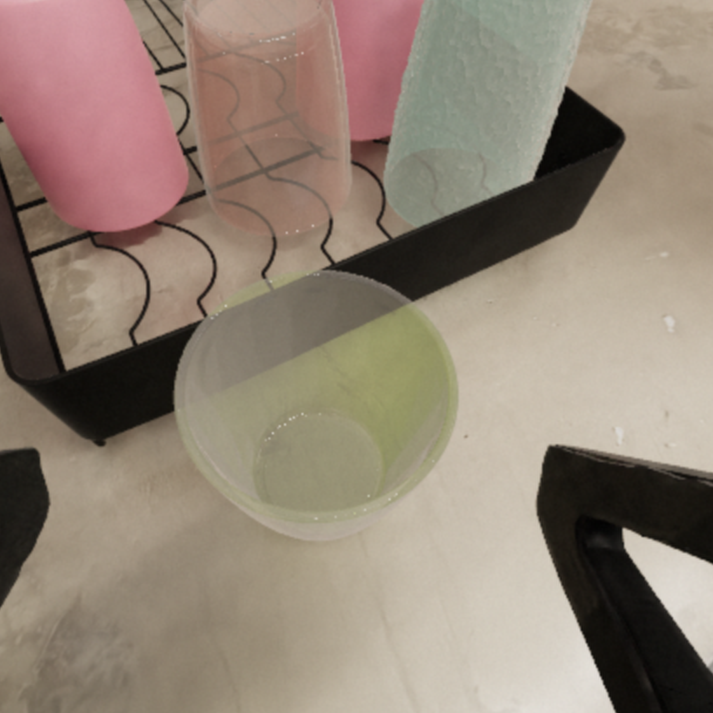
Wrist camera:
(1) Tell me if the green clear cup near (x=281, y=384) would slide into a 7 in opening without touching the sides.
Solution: Yes.
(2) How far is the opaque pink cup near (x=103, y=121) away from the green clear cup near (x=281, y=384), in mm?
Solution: 141 mm.
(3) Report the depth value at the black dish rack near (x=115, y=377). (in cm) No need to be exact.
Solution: 17 cm.
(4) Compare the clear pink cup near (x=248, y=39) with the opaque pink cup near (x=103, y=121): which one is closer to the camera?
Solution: The clear pink cup.
